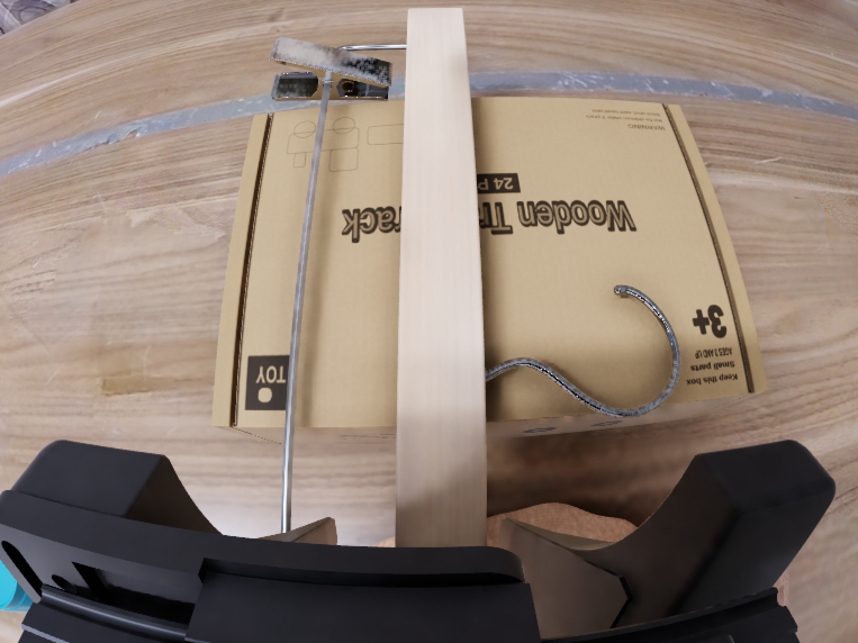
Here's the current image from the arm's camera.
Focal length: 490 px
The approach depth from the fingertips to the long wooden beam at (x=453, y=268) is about 4.6 centimetres.
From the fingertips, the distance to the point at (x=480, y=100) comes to 18.0 centimetres.
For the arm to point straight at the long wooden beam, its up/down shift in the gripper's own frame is 7.5 centimetres up.
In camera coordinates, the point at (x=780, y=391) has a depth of 21.3 centimetres.
